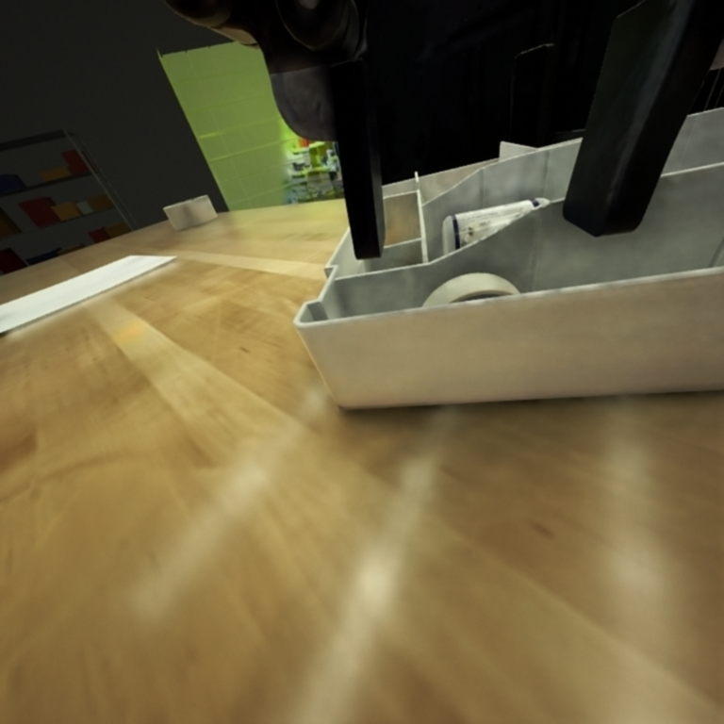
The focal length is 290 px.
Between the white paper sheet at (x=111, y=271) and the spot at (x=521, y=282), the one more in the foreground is the spot at (x=521, y=282).
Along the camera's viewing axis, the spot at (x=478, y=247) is 9 centimeters out.
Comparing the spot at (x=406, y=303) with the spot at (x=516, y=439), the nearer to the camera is the spot at (x=516, y=439).
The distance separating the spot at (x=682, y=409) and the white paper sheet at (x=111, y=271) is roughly 65 centimeters.
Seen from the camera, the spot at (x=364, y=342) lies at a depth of 8 centimeters.
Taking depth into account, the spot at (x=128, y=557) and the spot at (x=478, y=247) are 14 centimeters apart.
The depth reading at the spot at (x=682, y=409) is 8 centimeters.
